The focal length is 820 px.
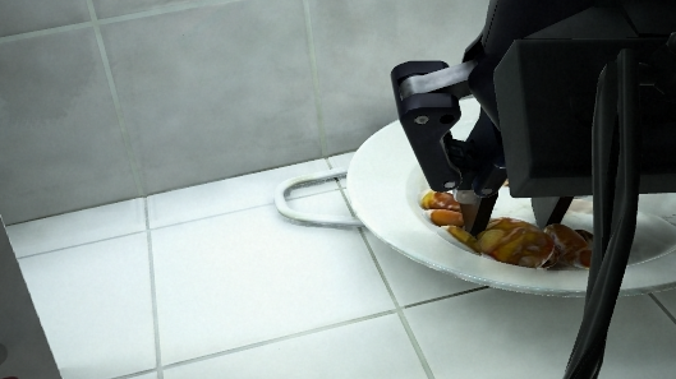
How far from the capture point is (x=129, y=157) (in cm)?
47.1

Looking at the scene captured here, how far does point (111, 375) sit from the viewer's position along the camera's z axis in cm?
36.3

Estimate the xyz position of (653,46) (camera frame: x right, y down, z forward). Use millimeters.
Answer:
(81, -37, 209)

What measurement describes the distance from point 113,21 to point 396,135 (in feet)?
0.550

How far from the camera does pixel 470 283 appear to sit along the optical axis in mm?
392

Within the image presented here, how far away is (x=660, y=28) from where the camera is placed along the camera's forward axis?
21.2 cm

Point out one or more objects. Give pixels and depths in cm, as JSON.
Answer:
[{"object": "white plate", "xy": [389, 216], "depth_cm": 39.5}]

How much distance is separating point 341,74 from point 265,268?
129mm

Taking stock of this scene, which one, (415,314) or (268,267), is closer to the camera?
(415,314)

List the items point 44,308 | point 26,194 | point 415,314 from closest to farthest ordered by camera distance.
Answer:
point 415,314 < point 44,308 < point 26,194

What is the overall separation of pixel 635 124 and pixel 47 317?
312 millimetres

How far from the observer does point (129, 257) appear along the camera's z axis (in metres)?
0.436

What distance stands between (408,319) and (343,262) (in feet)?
0.179

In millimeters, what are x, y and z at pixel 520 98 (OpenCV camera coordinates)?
(45, -23, 203)

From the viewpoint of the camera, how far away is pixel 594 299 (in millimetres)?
171

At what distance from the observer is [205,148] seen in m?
0.479

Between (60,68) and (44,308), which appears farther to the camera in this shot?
(60,68)

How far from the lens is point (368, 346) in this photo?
0.363 metres
